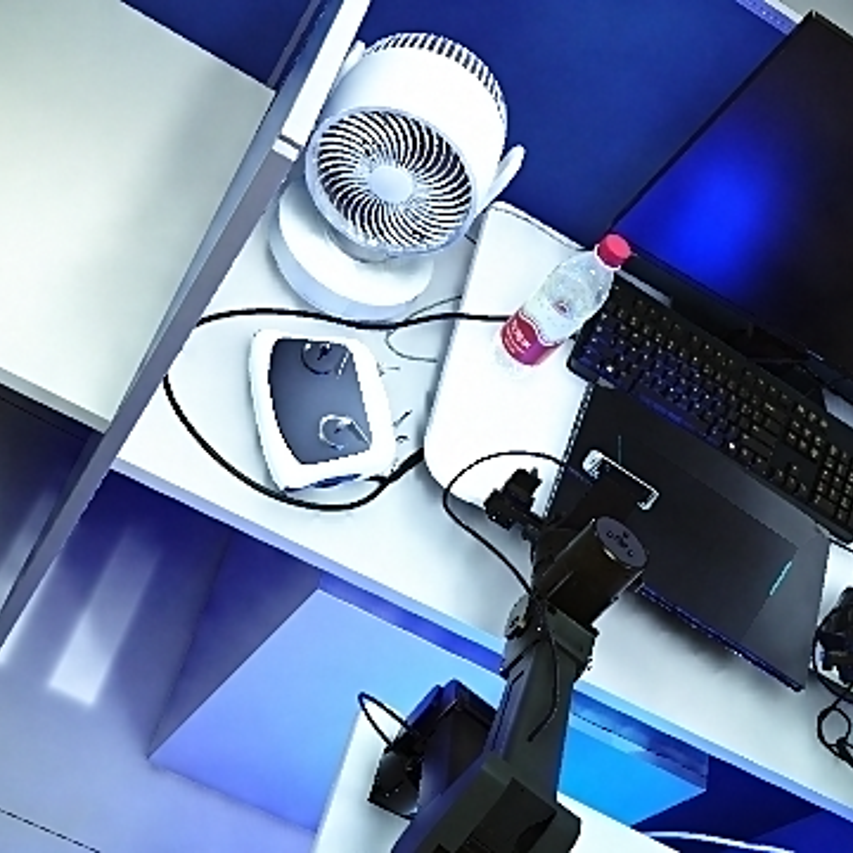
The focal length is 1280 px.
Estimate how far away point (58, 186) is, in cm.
138.9
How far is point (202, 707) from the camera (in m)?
1.72
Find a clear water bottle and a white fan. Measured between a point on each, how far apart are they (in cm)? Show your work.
Clear water bottle: pixel (548, 304), depth ≈ 139.4 cm
White fan: pixel (430, 164), depth ≈ 131.1 cm
Difference across the image ≈ 18.6 cm
Depth difference = 139.4 − 131.1 = 8.3 cm
Straight-line distance = √(difference across the image² + depth difference²) = √(18.6² + 8.3²) = 20.4 cm
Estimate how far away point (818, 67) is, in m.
1.27
